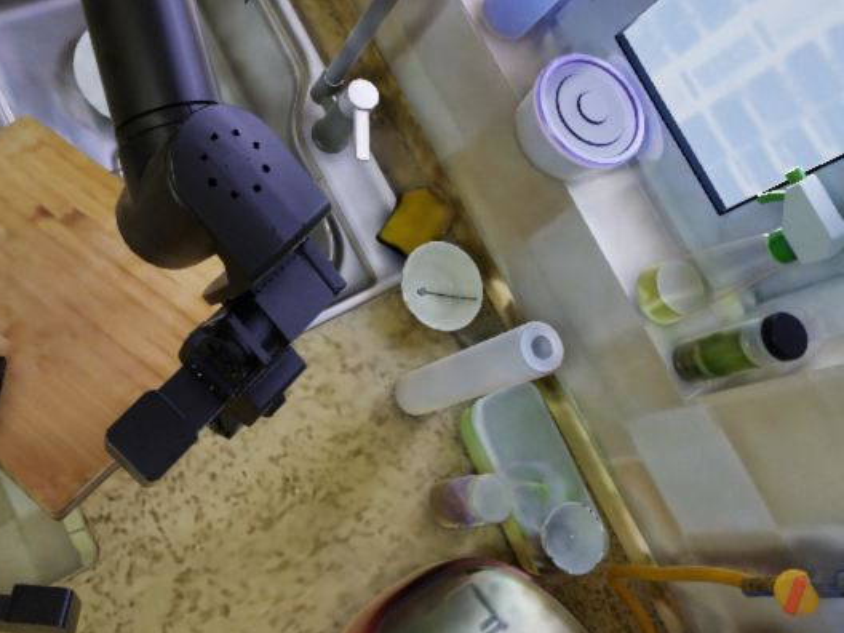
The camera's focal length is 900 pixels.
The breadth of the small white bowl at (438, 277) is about 10.5 cm.
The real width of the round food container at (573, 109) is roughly 13.2 cm.
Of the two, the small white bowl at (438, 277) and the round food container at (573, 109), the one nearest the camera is the round food container.
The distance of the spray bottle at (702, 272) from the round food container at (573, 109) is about 21.9 cm.
